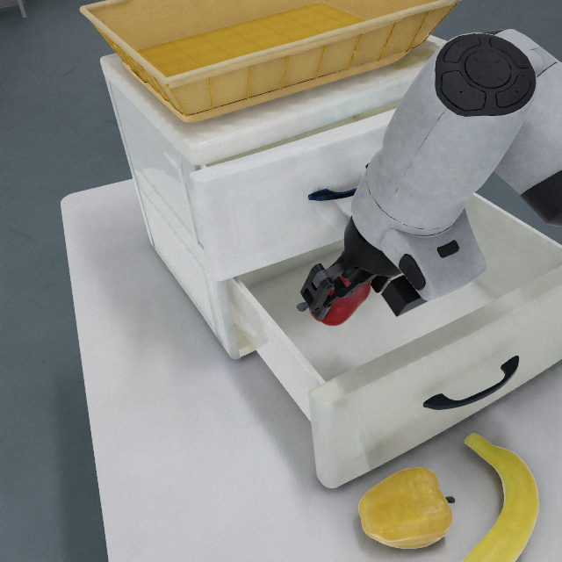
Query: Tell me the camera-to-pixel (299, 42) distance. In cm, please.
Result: 66.6
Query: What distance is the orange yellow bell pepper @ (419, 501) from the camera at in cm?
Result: 62.4
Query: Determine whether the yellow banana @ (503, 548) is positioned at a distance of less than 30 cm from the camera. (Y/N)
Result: N
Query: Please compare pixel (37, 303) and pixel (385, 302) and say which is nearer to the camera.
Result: pixel (385, 302)
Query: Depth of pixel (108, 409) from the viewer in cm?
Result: 82.6
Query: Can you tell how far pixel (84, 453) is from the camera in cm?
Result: 168.0
